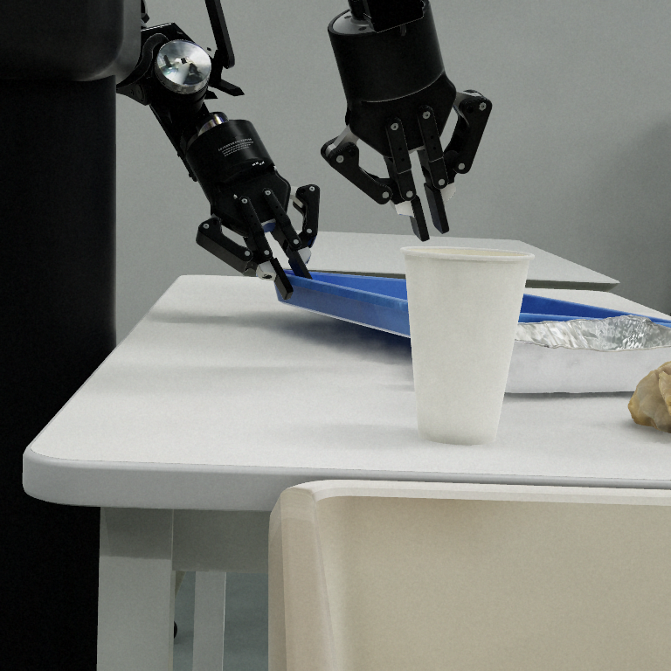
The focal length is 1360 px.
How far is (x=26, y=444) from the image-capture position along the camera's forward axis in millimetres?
1169

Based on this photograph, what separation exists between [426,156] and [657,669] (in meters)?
0.448

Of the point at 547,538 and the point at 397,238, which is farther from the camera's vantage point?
the point at 397,238

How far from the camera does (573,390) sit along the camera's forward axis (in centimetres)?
97.6

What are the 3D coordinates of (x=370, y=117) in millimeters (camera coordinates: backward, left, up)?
(-984, -25, 158)

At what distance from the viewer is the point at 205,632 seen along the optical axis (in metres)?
1.849

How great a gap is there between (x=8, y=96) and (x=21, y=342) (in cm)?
20.7

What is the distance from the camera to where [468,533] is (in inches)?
26.97

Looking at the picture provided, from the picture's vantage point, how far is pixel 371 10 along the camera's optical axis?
2.961 feet

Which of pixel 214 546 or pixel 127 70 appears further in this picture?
pixel 127 70

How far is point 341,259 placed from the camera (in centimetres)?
231.9

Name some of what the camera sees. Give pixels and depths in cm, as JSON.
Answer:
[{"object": "white paper cup", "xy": [479, 288], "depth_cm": 76.3}]

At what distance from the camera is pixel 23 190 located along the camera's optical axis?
1140mm

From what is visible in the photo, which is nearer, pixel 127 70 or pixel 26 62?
pixel 26 62

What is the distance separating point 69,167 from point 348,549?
0.577 meters

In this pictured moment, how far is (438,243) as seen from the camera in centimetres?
295.8

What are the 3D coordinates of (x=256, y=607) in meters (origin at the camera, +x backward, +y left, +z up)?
(-2.789, 0.163, -0.560)

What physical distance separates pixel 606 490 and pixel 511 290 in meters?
0.136
